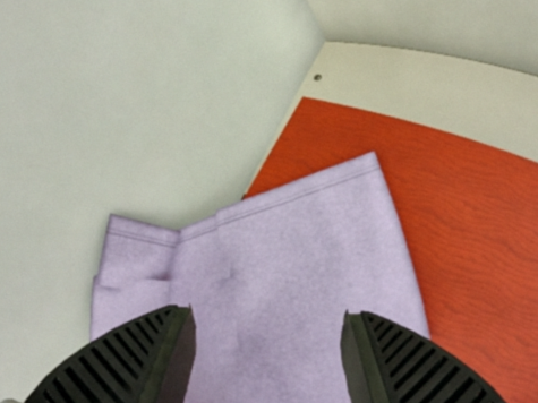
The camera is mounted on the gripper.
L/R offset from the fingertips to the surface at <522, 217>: 0.19 m right
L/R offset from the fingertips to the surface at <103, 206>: 0.17 m left
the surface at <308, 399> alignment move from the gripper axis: 0.03 m right / 0.13 m down
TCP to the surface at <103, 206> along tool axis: 0.18 m
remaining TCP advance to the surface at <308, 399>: 0.07 m
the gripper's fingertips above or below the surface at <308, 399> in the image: above
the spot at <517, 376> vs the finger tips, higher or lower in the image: lower
